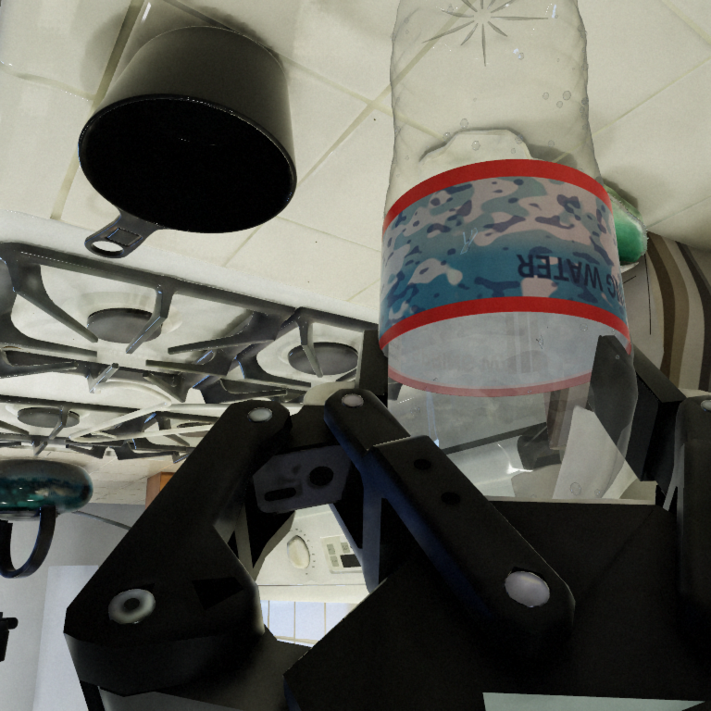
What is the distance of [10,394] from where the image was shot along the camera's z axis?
28.68 inches

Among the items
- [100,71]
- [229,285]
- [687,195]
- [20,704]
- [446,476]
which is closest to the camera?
[446,476]

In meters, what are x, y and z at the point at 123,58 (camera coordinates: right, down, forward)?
(-0.103, -0.132, 0.259)

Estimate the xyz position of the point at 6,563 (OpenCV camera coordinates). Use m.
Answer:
(-0.644, 0.384, 1.080)

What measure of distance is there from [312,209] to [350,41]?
12.6cm

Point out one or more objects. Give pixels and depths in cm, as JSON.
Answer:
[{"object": "black cup-like pot", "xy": [230, 120], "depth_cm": 29.0}, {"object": "dark teal kettle", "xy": [35, 502], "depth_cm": 104.1}, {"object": "burner grate", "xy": [14, 268], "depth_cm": 40.5}]

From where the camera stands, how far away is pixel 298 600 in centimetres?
97.5

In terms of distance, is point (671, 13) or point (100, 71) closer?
point (671, 13)

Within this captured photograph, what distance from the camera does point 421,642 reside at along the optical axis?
0.072 m

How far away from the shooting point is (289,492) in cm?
11.8

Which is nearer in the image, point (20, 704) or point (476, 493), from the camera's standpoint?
point (476, 493)

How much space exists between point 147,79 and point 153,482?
116.6 cm

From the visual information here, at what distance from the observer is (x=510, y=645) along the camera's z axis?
6.8cm

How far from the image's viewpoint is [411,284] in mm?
140

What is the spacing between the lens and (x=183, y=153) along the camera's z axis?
0.301 meters

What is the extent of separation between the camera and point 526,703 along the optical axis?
0.210 ft

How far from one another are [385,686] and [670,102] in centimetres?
31.7
